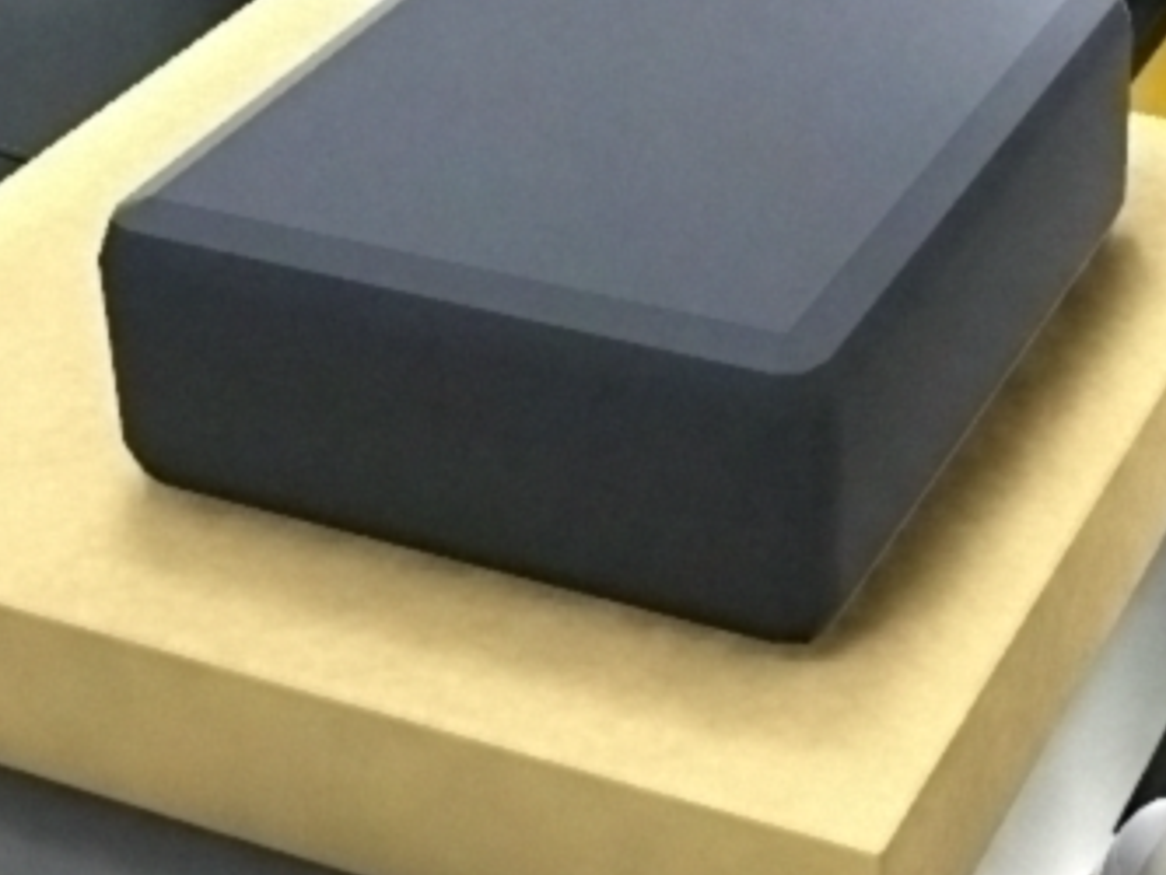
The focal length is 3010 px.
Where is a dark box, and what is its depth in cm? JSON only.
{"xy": [656, 271], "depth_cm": 59.1}
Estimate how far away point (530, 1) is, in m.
0.705
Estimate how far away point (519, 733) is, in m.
0.575
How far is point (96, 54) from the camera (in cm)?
223.2
